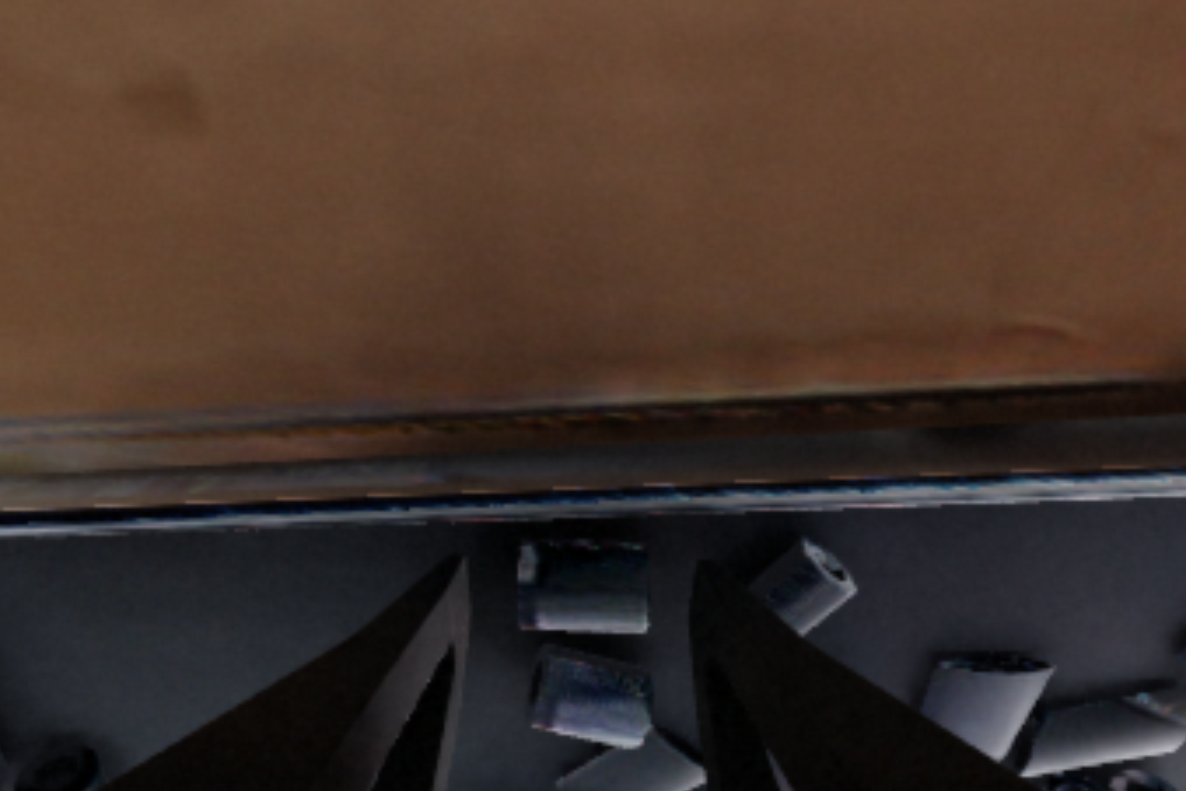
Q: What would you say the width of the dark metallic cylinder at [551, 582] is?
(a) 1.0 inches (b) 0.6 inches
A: (b)
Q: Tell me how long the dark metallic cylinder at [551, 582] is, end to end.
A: 0.9 inches.
